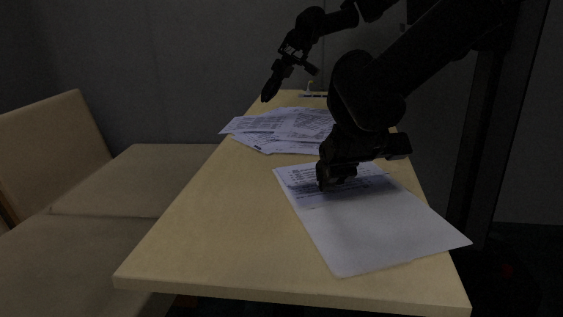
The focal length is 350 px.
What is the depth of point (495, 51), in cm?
94.5
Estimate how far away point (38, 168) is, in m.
1.661
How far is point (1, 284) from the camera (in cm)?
108.3
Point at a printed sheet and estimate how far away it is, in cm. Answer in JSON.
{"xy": [249, 120], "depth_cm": 139.1}
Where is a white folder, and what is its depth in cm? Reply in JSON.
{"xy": [357, 234], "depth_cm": 71.8}
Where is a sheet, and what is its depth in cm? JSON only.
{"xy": [297, 177], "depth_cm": 94.1}
